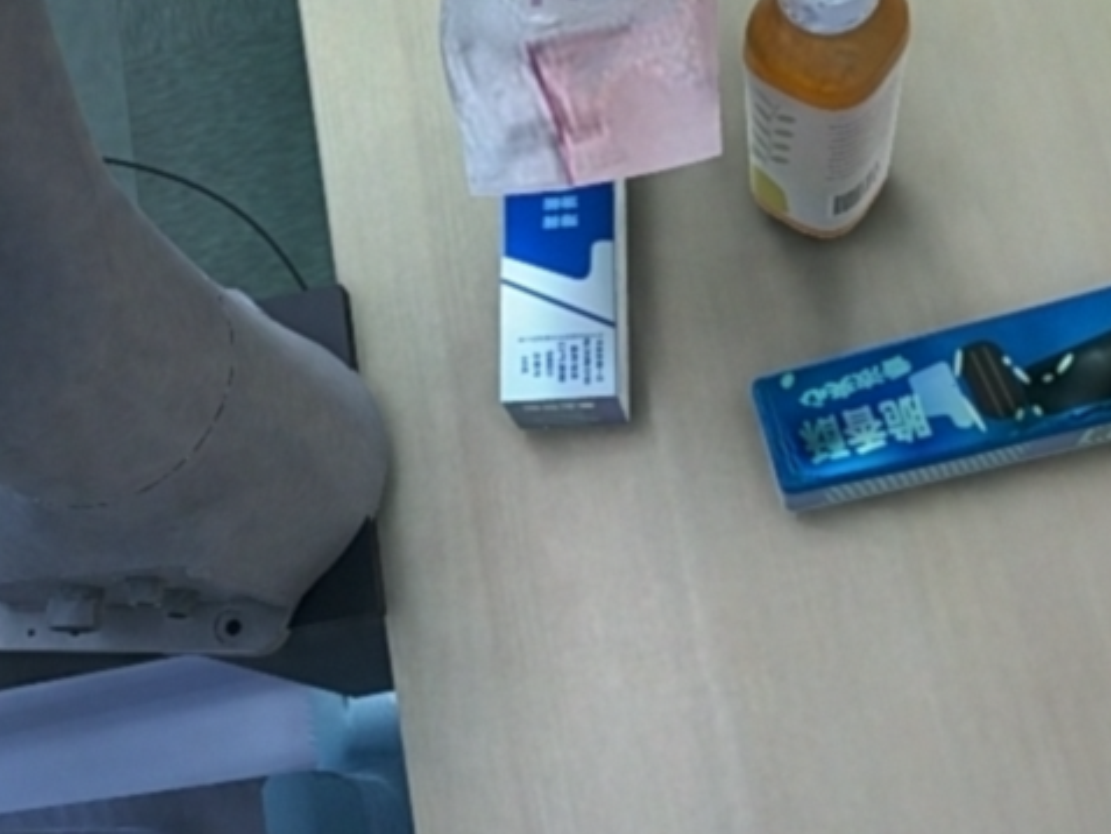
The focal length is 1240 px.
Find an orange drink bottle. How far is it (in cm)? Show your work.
Position in the image: (818, 152)
Endpoints: (747, 107), (898, 103)
Size in pixels = sqrt((898 - 747)**2 + (107 - 103)**2) = 151 px
True size ~ 6.6 cm
Distance from the camera = focal length * true size / size in pixels = 1240 * 6.6 / 151 = 54.2 cm
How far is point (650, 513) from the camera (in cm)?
59.4
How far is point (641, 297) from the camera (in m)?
0.623
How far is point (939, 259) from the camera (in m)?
0.610
